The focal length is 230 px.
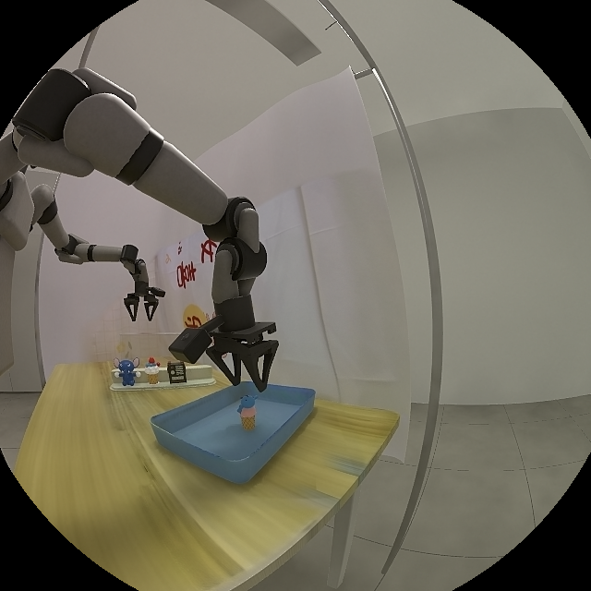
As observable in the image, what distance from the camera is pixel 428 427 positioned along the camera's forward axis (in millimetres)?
364

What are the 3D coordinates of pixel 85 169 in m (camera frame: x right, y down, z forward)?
(-0.190, -0.114, 0.123)

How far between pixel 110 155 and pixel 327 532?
4.044 ft

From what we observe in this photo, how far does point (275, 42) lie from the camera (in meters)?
0.734

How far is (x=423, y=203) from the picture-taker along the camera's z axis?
393 millimetres

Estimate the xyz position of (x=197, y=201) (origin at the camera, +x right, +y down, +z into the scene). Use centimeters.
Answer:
(-11.1, -10.6, 23.0)

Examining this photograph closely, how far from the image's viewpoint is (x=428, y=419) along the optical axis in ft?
1.214

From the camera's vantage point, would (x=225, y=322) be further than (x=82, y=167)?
Yes

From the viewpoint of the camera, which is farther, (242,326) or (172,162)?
(242,326)

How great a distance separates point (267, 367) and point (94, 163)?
33.6cm

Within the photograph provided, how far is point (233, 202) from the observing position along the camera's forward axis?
0.273m

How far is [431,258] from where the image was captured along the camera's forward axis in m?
0.387

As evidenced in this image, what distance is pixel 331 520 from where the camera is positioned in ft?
2.159

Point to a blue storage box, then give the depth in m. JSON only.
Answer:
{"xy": [197, 429], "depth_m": 0.324}

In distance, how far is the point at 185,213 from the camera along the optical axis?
242 millimetres

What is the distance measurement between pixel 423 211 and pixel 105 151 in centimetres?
50.5

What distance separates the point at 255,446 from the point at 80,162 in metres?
0.404

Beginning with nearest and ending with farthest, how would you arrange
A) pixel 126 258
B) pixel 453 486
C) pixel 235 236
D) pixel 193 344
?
pixel 193 344
pixel 235 236
pixel 126 258
pixel 453 486
